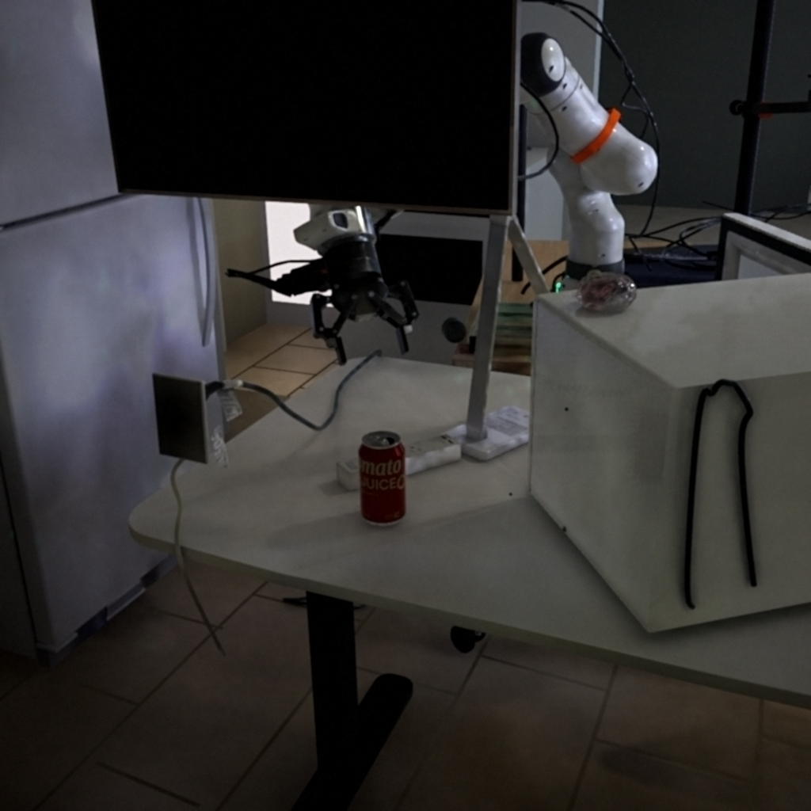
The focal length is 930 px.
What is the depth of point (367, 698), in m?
2.059
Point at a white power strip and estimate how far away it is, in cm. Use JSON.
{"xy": [415, 458], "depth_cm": 144.9}
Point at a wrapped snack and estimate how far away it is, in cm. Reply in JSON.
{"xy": [600, 291], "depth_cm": 116.7}
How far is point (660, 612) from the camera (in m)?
1.043
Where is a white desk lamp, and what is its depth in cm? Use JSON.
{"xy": [493, 431], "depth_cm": 156.1}
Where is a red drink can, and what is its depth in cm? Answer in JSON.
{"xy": [378, 446], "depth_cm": 127.2}
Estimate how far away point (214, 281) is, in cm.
241.0
